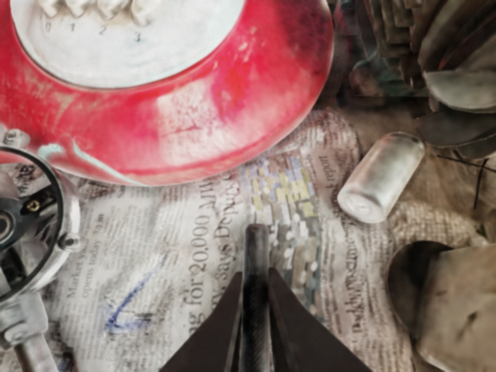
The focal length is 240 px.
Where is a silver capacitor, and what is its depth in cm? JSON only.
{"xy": [394, 153], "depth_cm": 13.0}
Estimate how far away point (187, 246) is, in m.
0.137
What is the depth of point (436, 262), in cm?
13.0
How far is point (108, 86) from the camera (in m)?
0.123
